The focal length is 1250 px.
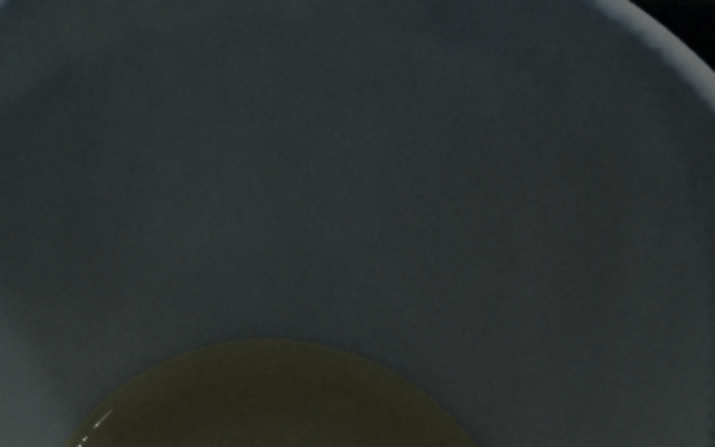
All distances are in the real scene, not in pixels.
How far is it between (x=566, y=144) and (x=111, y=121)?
0.052m

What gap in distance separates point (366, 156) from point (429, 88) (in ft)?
0.052

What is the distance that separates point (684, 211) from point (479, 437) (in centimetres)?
6.2

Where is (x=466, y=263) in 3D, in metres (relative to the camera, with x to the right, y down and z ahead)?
(0.014, 0.005, 0.166)

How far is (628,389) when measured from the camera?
0.485ft

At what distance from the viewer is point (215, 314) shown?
182 millimetres

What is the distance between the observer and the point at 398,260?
173mm

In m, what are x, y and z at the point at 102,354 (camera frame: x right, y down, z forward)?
(-0.036, 0.019, 0.174)

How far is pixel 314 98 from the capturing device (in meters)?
0.154

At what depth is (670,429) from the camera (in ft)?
0.453

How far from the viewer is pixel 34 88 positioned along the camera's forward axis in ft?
0.436

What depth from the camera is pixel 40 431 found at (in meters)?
0.168

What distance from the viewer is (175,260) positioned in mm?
172

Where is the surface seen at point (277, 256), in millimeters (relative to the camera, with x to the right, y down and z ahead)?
(-11, 5, 176)

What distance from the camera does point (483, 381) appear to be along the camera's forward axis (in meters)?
0.176
